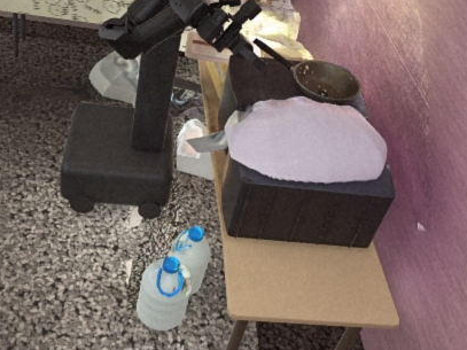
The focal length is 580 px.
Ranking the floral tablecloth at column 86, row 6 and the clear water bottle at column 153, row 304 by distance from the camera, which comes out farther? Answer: the floral tablecloth
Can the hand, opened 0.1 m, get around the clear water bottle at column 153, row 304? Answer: no
